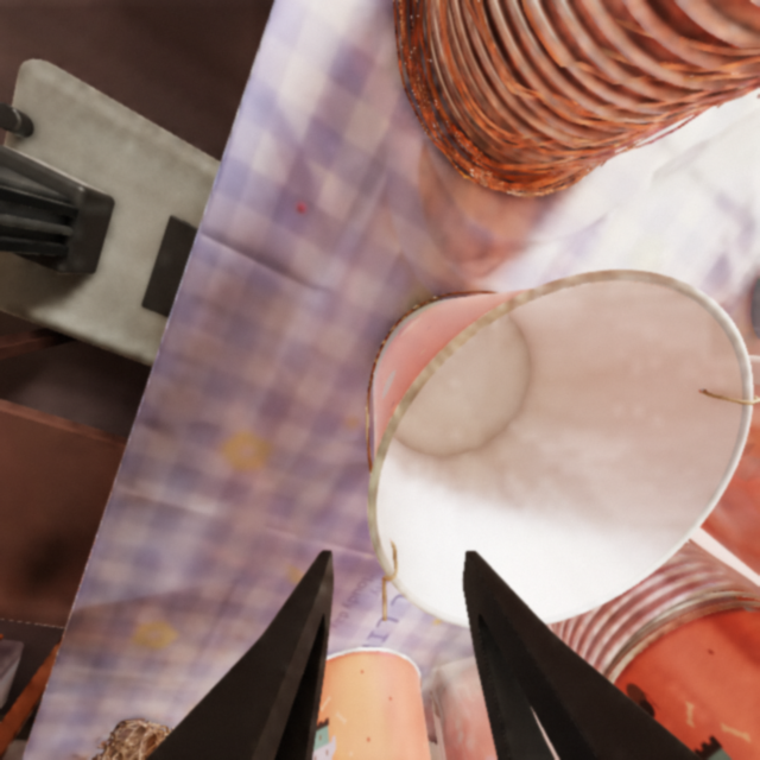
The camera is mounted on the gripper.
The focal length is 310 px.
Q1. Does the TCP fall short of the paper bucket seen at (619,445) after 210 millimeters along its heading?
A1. no

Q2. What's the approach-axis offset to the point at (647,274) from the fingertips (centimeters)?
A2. About 3.4 centimeters, forward only.

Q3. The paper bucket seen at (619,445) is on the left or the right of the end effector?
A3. Hmm, right.

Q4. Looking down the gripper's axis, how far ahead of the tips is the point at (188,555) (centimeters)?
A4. 13.1 centimeters forward.

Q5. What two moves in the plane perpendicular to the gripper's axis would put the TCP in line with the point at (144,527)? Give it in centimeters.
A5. In the gripper's frame, pointing the fingers straight at the point at (144,527) calls for a shift of 19.6 centimeters left and 10.9 centimeters down.

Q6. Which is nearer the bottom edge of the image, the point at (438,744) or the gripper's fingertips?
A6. The point at (438,744) is nearer the bottom of the image than the gripper's fingertips.

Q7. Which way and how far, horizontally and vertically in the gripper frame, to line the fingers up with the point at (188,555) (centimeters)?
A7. Aligning the claw with the point at (188,555) in the gripper's frame takes 17.0 centimeters left and 14.3 centimeters down.

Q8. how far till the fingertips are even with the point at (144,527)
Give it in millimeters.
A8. Still 127 millimeters.

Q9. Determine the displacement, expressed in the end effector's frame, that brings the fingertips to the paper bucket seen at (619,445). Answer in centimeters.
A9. Move the gripper 13.7 centimeters right, 1.2 centimeters down and 9.0 centimeters forward.

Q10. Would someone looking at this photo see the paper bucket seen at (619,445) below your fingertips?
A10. No.

